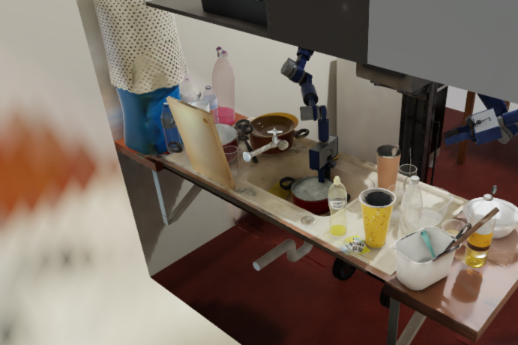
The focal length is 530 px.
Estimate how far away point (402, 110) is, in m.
2.475
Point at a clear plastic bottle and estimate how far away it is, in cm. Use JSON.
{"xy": [337, 196], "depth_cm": 171.0}
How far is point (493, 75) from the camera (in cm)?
106.4
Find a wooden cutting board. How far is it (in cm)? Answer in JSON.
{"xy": [200, 151], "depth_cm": 205.9}
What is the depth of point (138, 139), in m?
2.311
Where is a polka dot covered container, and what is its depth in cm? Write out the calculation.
Location: (128, 37)
Edges: (103, 43), (176, 28)
Size in pixels = √((176 - 103)² + (43 - 28)²) = 75 px
Real size ≈ 28.7 cm
Depth = focal length × real size / size in pixels = 530 × 28.7 / 75 = 202.8 cm
